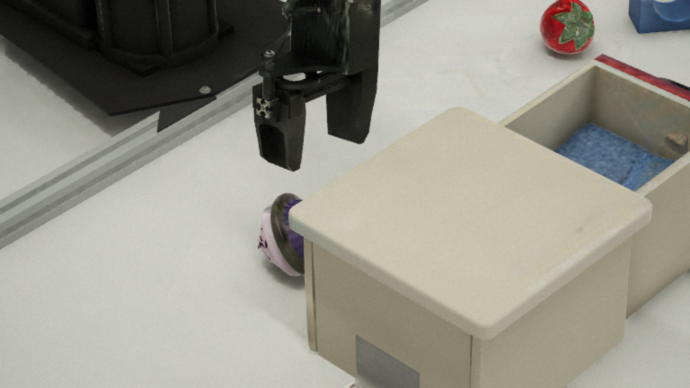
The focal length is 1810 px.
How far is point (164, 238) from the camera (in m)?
1.170
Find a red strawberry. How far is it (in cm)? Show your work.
Position in the image: (573, 33)
Edge pixels: (539, 26), (594, 26)
Size in the image = 594 − 539 = 55 px
Real size ≈ 4.0 cm
Distance = focal length × real size ÷ size in the image = 1810 × 4.0 ÷ 55 = 131.6 cm
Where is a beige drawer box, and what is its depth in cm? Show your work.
Position in the image: (401, 268)
Edge pixels: (289, 224), (627, 275)
Size in the image = √((627 − 289)² + (275 − 224)²) = 342 px
Real size ≈ 19.7 cm
Distance = focal length × real size ÷ size in the image = 1810 × 19.7 ÷ 342 = 104.3 cm
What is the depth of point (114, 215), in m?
1.192
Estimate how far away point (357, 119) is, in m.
1.099
